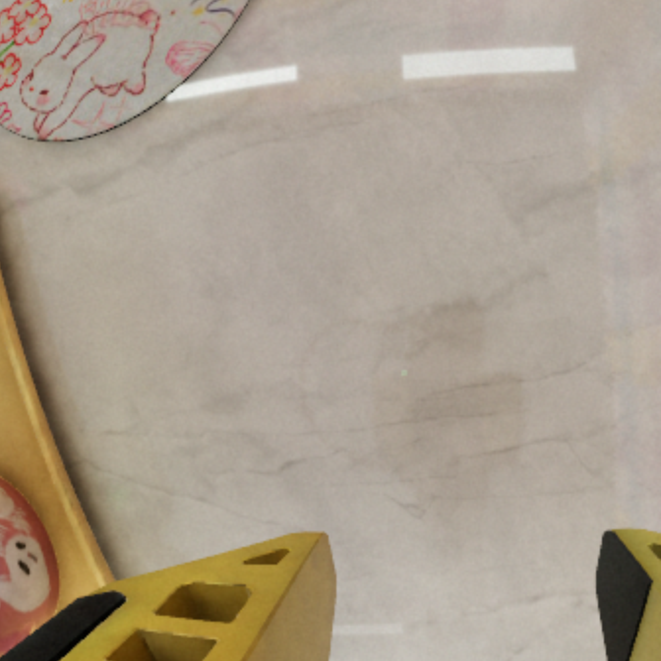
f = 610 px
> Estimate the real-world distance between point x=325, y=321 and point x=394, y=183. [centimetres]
It comes to 5.9 cm.
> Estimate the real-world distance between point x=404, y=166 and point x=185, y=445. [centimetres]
It comes to 14.2 cm.
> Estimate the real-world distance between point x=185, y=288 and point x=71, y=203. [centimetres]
It comes to 7.1 cm.
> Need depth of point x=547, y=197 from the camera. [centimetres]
21.9 cm from the camera.
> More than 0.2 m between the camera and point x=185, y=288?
yes
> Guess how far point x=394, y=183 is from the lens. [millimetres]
Approximately 230 mm.
